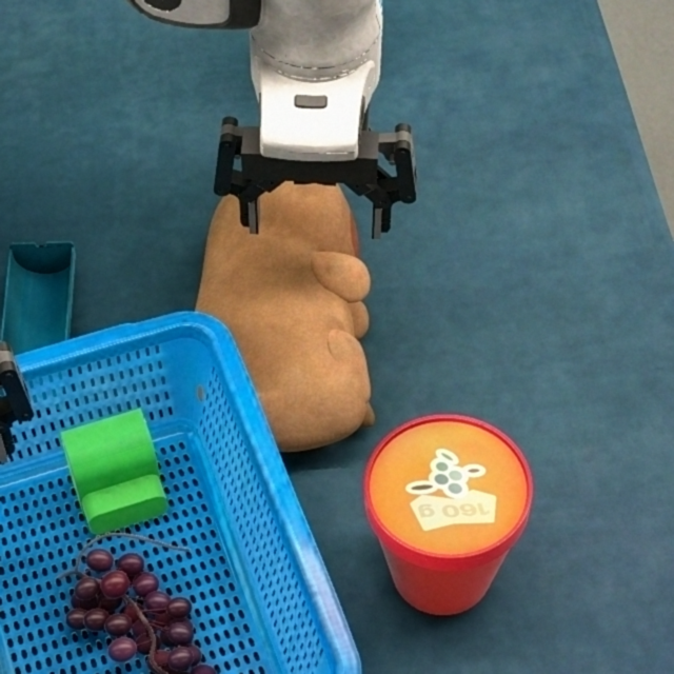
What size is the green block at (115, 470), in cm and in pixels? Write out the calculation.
Actual span ≈ 8.3 cm
Edges: (100, 420), (131, 524)
Span in the image = √((131 - 100)² + (524 - 420)²) = 109 px
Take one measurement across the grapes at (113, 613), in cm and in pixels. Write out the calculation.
Actual span ≈ 8.8 cm
Edges: (66, 624), (187, 598)
Span in the image = √((187 - 66)² + (624 - 598)²) = 124 px
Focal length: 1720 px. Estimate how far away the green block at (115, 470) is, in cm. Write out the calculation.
Distance from the camera = focal length × actual span / span in the image = 1720 × 8.3 / 109 = 131.0 cm
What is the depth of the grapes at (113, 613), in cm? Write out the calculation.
Distance from the camera = focal length × actual span / span in the image = 1720 × 8.8 / 124 = 122.1 cm
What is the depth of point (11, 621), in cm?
125.3
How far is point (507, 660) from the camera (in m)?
1.236
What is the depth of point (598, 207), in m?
1.488
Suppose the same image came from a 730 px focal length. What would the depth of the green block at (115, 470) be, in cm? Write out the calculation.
Distance from the camera = focal length × actual span / span in the image = 730 × 8.3 / 109 = 55.6 cm
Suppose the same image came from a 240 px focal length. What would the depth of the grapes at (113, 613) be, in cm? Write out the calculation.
Distance from the camera = focal length × actual span / span in the image = 240 × 8.8 / 124 = 17.0 cm
